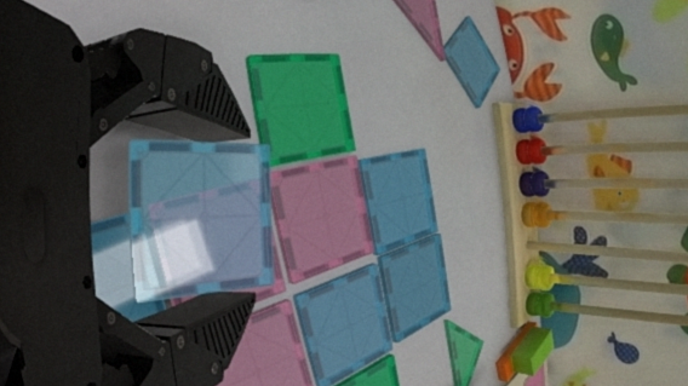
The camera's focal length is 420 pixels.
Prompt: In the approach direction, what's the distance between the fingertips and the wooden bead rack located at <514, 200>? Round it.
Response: Approximately 0.27 meters.

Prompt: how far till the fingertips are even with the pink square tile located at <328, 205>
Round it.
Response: It's 0.09 meters.

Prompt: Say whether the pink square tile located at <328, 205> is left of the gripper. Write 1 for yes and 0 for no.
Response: 0

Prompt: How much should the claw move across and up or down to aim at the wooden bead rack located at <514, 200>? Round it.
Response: The move is 0.20 meters to the right and 0.02 meters up.

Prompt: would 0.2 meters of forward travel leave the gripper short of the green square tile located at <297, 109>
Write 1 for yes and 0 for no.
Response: 0

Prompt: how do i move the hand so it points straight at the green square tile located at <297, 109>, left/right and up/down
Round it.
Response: Shift it 0.01 meters to the right and 0.07 meters up.

